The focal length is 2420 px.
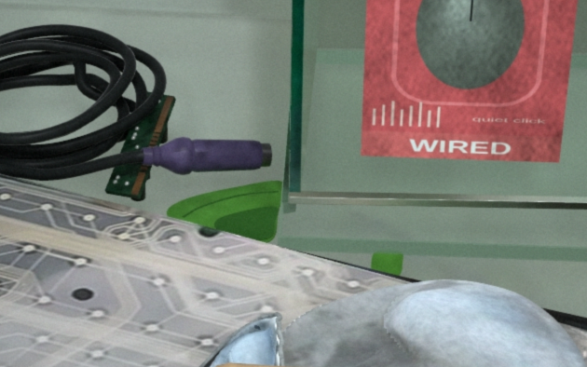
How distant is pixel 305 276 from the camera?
77.2 centimetres

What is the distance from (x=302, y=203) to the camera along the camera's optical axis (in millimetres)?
805

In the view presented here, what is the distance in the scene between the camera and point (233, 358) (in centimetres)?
66.6

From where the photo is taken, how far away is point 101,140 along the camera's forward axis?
0.834 m

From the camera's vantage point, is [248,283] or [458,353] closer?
[458,353]

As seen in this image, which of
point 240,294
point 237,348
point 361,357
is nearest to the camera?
point 237,348

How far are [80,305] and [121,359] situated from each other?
1.25 inches

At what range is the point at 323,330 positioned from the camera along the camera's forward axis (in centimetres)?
72.5

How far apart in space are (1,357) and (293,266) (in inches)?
3.98

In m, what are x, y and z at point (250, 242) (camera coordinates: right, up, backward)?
(-0.014, -0.019, -0.788)

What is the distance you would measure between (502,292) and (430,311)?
3.5 centimetres

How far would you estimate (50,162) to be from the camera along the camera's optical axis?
82.7cm

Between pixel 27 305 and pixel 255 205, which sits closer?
pixel 27 305

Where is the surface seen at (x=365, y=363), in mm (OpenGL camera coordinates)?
(21, -53, -708)

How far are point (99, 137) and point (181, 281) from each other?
85mm

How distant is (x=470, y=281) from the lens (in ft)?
2.461

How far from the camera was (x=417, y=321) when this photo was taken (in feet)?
2.350

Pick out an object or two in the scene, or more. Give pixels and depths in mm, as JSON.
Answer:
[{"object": "black coiled cable", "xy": [31, 161], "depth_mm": 826}]
